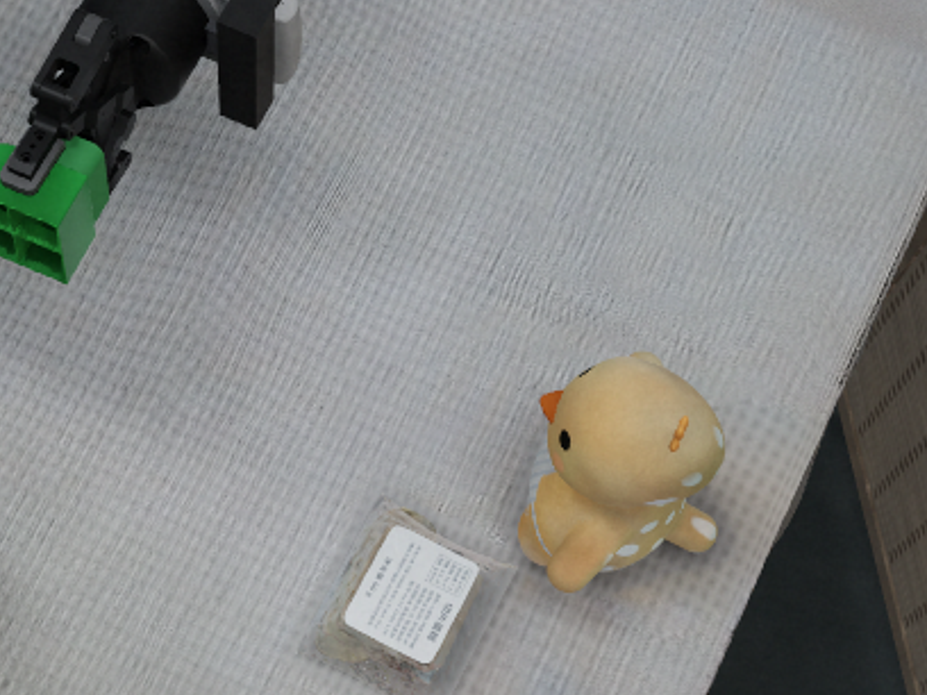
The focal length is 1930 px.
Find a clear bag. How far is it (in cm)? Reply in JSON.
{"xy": [407, 603], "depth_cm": 124.9}
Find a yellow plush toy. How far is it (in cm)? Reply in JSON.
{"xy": [616, 466], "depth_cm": 113.5}
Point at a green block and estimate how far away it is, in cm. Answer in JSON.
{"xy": [28, 230], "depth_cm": 108.6}
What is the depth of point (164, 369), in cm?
133.3
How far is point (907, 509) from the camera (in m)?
1.885
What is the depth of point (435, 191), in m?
1.371
